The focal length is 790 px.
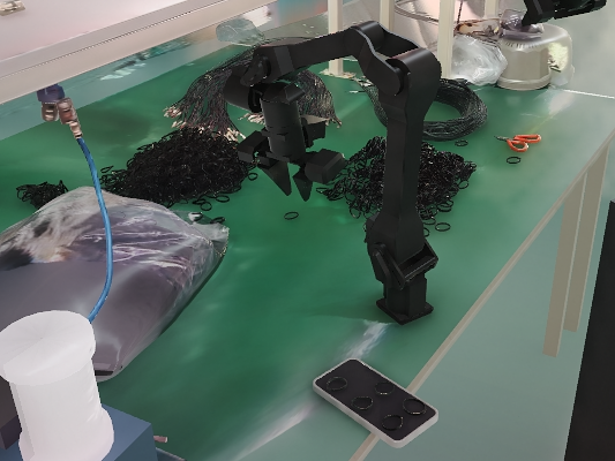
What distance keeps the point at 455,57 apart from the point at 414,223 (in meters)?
1.082

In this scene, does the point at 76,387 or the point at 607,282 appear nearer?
the point at 76,387

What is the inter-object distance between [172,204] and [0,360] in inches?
36.14

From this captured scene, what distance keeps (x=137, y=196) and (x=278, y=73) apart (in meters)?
0.508

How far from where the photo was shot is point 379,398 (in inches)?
40.29

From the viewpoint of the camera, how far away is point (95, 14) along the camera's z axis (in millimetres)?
1064

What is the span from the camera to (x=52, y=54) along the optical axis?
0.937m

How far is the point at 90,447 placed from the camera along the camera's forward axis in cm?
67.6

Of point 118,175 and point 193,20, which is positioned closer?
point 193,20

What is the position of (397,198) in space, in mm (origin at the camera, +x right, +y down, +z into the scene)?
(126, -44, 1102)

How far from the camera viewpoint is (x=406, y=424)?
980mm

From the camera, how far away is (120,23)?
1.026 m

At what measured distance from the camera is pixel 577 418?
1762 mm

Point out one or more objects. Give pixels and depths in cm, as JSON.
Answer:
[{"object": "blue air hose", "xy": [109, 236], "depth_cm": 108.5}, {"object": "phone", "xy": [359, 370], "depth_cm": 107.3}]

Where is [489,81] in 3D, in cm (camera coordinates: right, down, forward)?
(46.8, -38.4, 201.9)

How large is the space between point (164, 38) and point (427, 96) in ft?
1.246

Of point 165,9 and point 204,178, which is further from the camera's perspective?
point 204,178

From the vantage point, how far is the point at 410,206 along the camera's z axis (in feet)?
3.682
